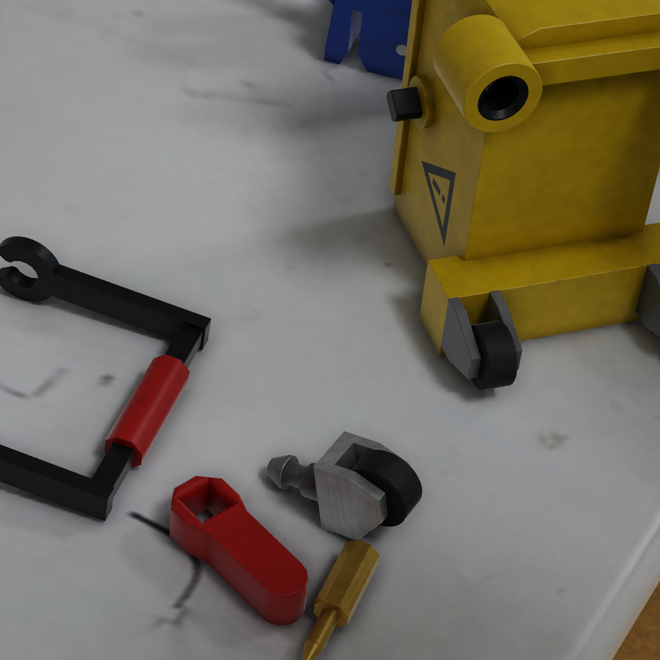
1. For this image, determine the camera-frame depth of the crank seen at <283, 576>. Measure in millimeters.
562
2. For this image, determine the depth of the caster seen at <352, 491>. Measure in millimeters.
577
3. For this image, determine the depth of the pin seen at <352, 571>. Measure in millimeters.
570
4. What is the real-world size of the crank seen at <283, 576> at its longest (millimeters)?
60
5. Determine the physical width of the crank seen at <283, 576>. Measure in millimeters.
22
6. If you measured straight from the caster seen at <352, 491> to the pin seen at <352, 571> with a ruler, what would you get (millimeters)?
26
